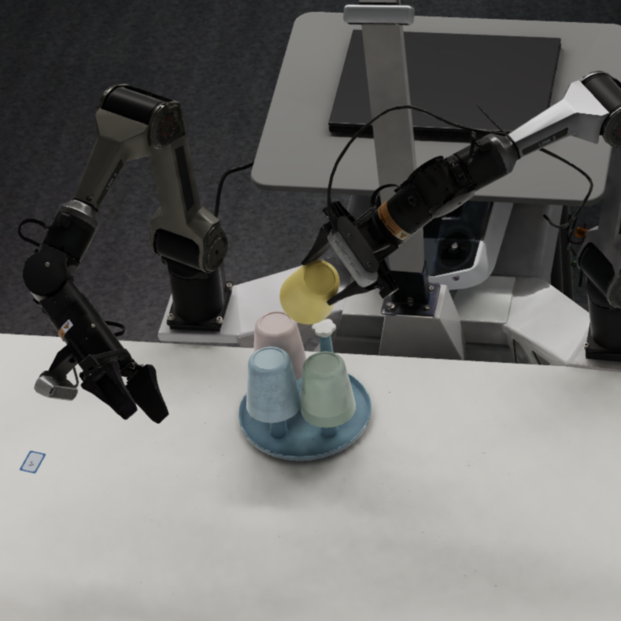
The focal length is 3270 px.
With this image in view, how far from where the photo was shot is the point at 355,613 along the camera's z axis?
4.196 meters

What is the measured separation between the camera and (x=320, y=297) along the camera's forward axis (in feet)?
14.069

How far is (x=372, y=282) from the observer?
13.680 ft

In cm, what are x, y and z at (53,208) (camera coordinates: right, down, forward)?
(-47.4, -18.7, 602.3)

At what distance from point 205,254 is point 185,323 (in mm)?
140

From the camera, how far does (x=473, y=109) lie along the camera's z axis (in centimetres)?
481.8

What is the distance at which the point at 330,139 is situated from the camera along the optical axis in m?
4.822

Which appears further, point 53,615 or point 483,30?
point 483,30

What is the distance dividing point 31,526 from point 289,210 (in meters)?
1.704

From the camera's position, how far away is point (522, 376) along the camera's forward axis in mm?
4498

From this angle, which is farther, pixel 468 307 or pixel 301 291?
pixel 468 307

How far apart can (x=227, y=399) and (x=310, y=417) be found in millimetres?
179

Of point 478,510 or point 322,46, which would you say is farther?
point 322,46

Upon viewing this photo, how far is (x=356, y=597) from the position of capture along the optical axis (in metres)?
4.216

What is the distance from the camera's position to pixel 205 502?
436.7cm

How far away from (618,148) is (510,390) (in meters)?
0.392

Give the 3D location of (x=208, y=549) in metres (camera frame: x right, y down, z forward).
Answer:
(-0.134, 0.315, 4.302)
